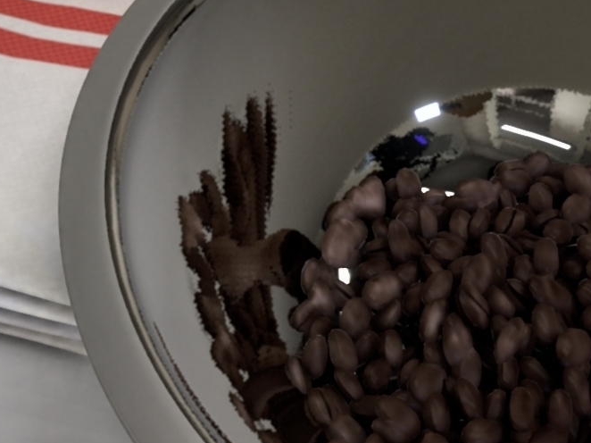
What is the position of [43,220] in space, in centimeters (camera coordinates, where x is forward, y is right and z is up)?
(23.0, -6.2, 0.0)

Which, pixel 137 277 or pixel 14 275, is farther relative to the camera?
pixel 14 275

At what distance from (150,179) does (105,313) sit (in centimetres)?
4.1

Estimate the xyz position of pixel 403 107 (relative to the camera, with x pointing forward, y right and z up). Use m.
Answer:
(0.259, 0.030, 0.032)

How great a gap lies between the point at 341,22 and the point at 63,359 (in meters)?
0.111

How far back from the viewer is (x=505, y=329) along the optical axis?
219 millimetres

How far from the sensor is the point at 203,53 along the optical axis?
8.17 inches

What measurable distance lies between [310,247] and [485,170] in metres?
0.058

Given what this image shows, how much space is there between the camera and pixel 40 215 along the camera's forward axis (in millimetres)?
231

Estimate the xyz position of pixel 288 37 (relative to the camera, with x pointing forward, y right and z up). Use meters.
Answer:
(0.231, -0.002, 0.045)

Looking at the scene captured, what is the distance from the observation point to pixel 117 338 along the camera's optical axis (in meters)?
0.150

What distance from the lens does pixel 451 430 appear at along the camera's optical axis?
22.0cm

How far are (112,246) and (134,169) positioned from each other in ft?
0.074

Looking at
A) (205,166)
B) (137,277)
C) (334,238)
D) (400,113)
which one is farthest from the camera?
(400,113)

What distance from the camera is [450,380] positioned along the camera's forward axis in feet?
0.727

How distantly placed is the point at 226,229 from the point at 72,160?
2.24 inches

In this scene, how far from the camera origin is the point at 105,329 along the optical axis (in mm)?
151

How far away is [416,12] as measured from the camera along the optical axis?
0.248 metres

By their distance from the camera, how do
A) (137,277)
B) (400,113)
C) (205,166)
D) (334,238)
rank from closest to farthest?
(137,277) → (205,166) → (334,238) → (400,113)

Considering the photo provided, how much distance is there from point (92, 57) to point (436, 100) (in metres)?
0.097

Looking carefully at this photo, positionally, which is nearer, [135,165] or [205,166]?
[135,165]

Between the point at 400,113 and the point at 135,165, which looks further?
the point at 400,113

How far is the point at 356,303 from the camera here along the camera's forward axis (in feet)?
0.762
